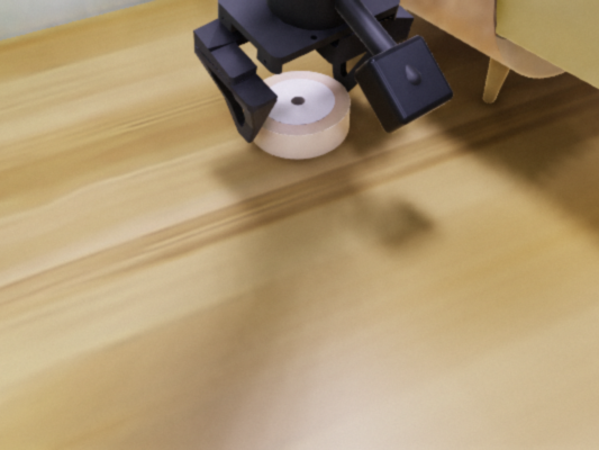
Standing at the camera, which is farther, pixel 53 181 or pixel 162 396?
pixel 53 181

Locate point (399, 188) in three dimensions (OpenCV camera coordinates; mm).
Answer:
(71, -26, 445)

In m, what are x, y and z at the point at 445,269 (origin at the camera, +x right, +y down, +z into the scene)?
(0.092, 0.028, 0.398)

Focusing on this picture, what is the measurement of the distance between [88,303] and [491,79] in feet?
1.10

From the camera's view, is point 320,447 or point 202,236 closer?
point 320,447

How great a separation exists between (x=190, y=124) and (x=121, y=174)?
2.82 inches

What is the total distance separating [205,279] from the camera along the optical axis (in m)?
0.40

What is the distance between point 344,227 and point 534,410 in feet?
0.53

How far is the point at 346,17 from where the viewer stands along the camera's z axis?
0.36 metres

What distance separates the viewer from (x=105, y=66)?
0.55m

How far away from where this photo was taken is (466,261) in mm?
401

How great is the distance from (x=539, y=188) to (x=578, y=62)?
3.90 inches

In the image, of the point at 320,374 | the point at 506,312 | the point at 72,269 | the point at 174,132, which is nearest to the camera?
the point at 320,374

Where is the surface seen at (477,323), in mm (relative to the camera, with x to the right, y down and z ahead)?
(104, 58, 371)

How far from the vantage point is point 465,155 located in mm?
465

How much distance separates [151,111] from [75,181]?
9.0 centimetres

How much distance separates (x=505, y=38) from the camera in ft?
1.35

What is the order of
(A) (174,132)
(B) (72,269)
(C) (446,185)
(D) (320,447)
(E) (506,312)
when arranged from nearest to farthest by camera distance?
(D) (320,447), (E) (506,312), (B) (72,269), (C) (446,185), (A) (174,132)

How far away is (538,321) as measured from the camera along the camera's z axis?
37.1 centimetres

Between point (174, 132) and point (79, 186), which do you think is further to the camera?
point (174, 132)

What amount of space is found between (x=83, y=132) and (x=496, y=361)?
1.143 feet

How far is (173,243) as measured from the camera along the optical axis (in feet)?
1.37

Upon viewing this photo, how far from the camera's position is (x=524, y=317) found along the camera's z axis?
1.223ft
